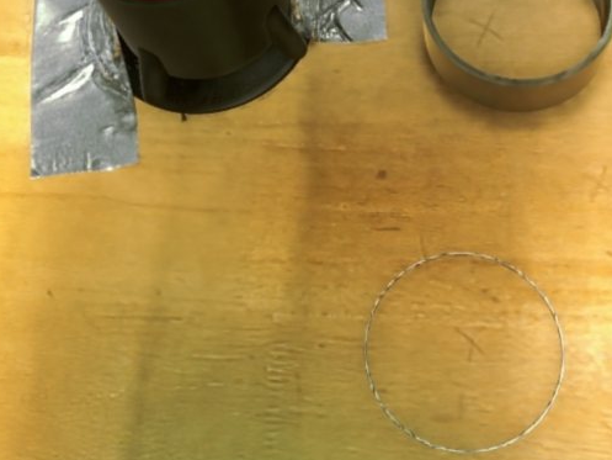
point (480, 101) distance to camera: 338 millimeters
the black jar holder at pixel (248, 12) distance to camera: 320 millimeters
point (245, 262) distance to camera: 334 millimeters
